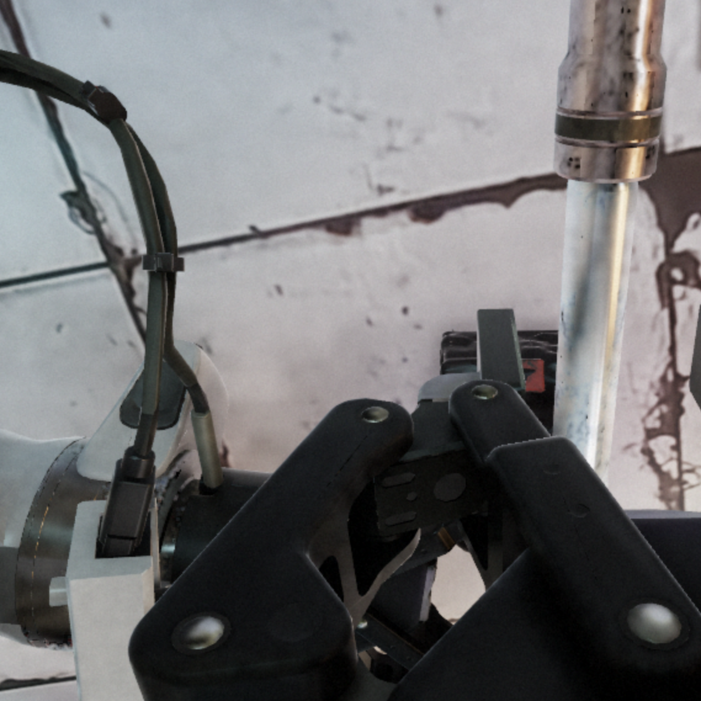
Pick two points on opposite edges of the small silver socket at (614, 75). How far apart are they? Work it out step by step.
Physical span ≈ 2.1 cm
Endpoints: (558, 72), (666, 79)
Span in the image = √((666 - 558)² + (79 - 72)²) = 108 px
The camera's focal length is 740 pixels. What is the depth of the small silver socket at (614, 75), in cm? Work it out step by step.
Depth = focal length · physical span / span in the image = 740 · 2.1 / 108 = 14.4 cm
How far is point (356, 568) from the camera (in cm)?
12.3
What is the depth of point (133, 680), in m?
0.217
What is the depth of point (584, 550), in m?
0.085
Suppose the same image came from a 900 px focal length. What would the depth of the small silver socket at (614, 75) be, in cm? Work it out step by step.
Depth = focal length · physical span / span in the image = 900 · 2.1 / 108 = 17.5 cm
